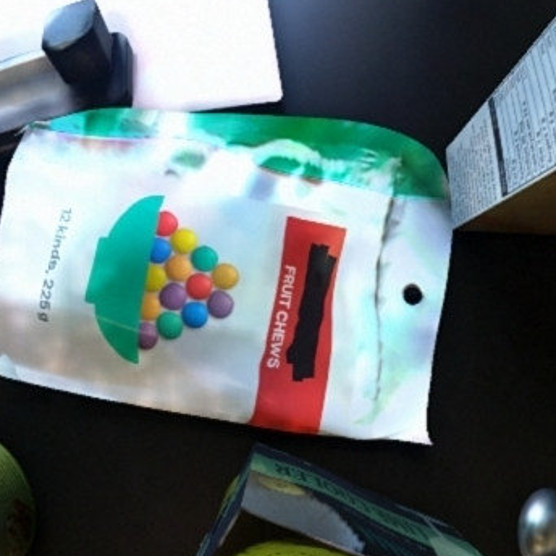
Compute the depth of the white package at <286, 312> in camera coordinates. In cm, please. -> Roughly 20.4 cm.
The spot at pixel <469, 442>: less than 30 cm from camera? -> Yes.
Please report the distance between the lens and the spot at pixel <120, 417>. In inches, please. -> Roughly 8.4 in.
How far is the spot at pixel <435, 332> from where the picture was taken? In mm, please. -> Roughly 216 mm.
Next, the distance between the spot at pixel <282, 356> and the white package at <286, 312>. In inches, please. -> Roughly 0.7 in.
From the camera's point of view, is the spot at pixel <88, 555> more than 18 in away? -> No.
